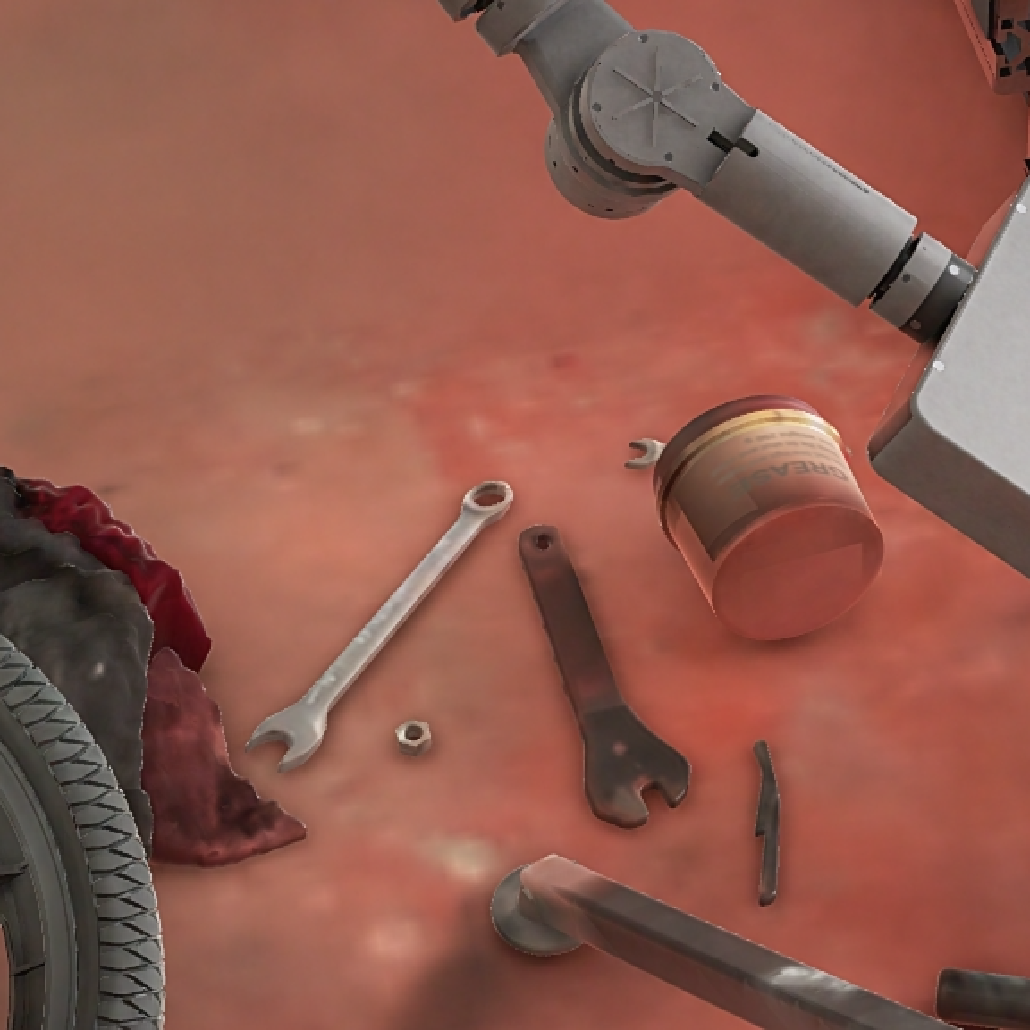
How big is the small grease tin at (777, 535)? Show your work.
Real span ≈ 12.5 cm
Edge pixels: (714, 407), (822, 625)
Apparent span = √((822 − 714)² + (625 − 407)²) = 243 px
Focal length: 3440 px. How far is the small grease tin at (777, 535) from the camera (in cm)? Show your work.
Distance from the camera = focal length × real span ÷ apparent span = 3440 × 12.5 ÷ 243 = 177.0 cm
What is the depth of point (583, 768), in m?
1.712
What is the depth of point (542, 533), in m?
1.823
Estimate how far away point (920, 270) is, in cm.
151.6
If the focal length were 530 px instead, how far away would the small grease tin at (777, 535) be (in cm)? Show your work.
Distance from the camera = focal length × real span ÷ apparent span = 530 × 12.5 ÷ 243 = 27.3 cm
